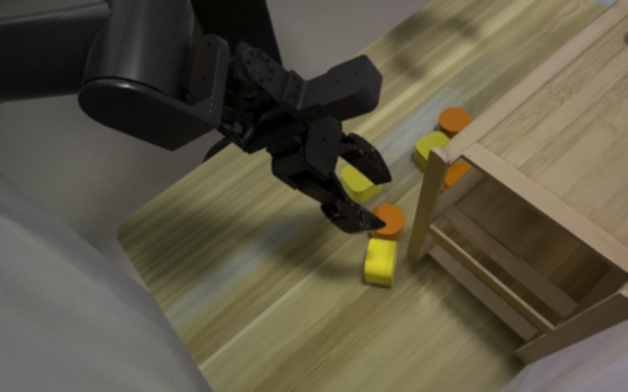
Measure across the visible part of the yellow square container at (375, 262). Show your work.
Actual size ≈ 6.2 cm
Endpoints: (373, 282), (378, 239)
Apparent size = √((378 - 373)² + (282 - 239)²) = 43 px
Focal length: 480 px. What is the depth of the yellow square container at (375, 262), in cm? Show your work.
Distance from the camera = focal length × actual size / apparent size = 480 × 6.2 / 43 = 69.2 cm
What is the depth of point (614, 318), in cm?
39.2
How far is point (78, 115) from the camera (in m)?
2.049
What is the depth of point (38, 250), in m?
0.601
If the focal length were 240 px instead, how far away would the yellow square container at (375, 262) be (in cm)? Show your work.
Distance from the camera = focal length × actual size / apparent size = 240 × 6.2 / 43 = 34.6 cm
